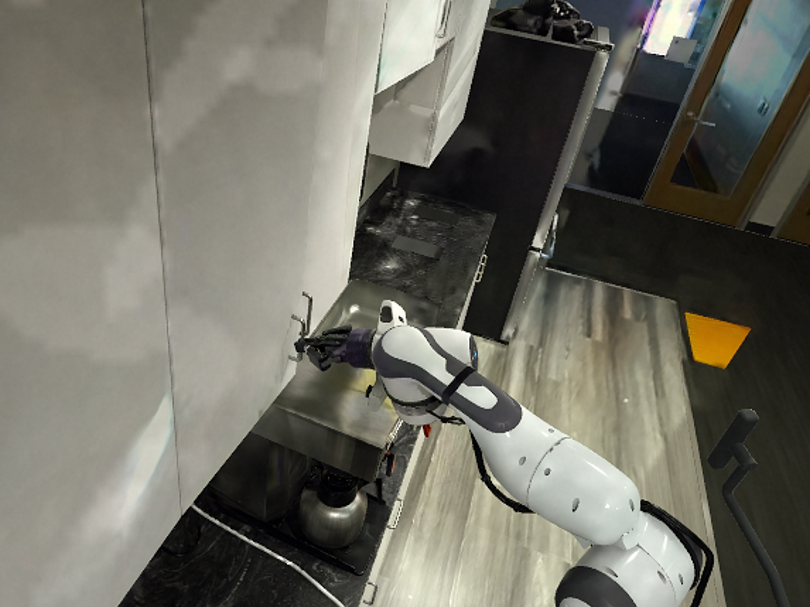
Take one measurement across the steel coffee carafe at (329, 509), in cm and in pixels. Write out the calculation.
Actual span ≈ 15.5 cm
Endpoints: (301, 502), (364, 518)
Span in the image = √((364 − 301)² + (518 − 502)²) = 65 px
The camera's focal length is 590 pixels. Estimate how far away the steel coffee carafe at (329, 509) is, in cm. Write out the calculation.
Distance from the camera = focal length × actual span ÷ span in the image = 590 × 15.5 ÷ 65 = 140.7 cm
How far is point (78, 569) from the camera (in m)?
0.69
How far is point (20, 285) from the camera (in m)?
0.48
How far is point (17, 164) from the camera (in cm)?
44.2
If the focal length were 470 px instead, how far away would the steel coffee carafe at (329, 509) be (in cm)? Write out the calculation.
Distance from the camera = focal length × actual span ÷ span in the image = 470 × 15.5 ÷ 65 = 112.1 cm
